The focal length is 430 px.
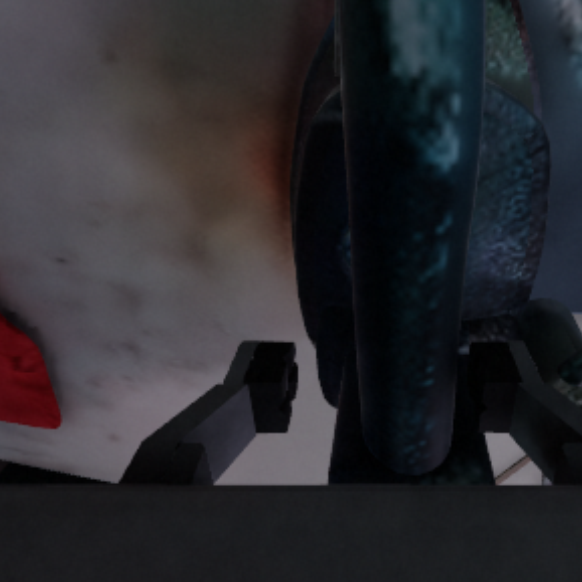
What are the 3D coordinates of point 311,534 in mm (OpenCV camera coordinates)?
(5, 36, 75)

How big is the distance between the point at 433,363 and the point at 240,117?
0.158 m

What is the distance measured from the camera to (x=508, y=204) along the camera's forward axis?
140mm

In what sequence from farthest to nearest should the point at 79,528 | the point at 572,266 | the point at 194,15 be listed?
the point at 572,266
the point at 194,15
the point at 79,528

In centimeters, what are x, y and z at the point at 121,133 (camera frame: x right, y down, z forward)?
(-8.3, -8.3, 22.8)

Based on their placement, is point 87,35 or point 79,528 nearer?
point 79,528

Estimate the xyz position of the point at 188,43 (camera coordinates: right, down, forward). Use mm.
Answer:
(-47, -117, 193)

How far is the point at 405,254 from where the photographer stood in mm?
89

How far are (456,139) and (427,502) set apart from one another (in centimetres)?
6.4

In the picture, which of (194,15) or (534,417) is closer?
(534,417)

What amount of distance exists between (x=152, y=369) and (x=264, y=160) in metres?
0.175

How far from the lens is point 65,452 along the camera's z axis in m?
0.398

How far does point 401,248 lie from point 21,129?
9.04 inches

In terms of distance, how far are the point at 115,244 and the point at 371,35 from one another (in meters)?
0.230

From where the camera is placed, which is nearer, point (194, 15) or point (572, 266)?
point (194, 15)

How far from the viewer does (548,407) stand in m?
0.094

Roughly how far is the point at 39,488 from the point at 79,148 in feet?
0.632

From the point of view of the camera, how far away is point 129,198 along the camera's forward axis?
9.85 inches

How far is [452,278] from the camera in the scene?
0.307 ft

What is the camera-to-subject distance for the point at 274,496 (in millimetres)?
82

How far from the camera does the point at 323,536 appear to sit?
75 mm

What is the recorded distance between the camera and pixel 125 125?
0.736 feet

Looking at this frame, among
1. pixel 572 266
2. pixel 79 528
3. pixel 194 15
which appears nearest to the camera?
pixel 79 528
